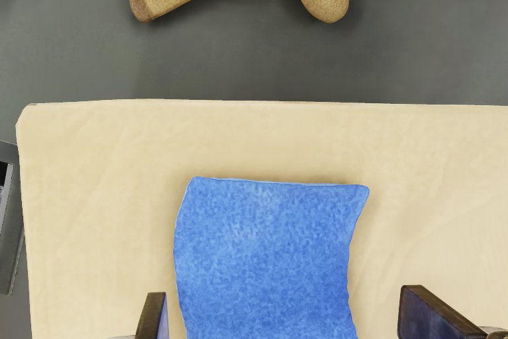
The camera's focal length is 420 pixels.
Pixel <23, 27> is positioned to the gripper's left.
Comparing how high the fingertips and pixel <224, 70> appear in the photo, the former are lower.
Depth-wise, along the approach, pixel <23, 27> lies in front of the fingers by 0.276 m.
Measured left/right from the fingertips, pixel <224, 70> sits 0.004 m to the left.
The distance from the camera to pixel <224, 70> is 0.409 m.
